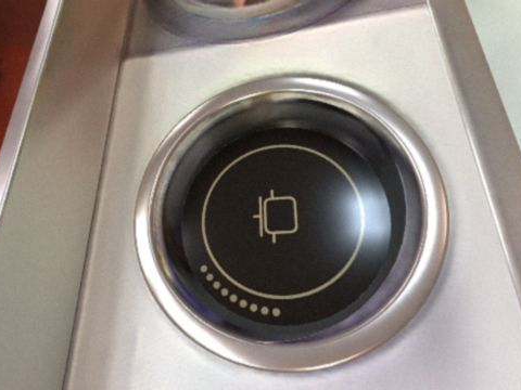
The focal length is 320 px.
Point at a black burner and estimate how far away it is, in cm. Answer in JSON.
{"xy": [289, 225], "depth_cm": 27.7}
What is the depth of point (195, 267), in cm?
28.2
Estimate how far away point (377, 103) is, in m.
0.25
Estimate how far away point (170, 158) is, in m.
0.28
